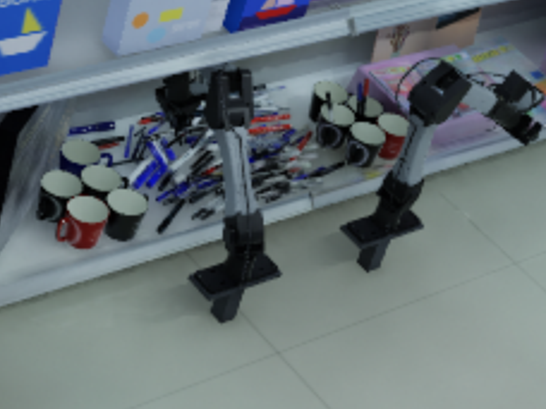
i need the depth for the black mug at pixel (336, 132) 4.20 m
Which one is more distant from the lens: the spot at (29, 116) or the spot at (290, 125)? The spot at (290, 125)
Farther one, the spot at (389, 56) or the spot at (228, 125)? The spot at (389, 56)
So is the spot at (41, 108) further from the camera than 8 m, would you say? Nope
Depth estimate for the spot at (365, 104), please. 4.30 m
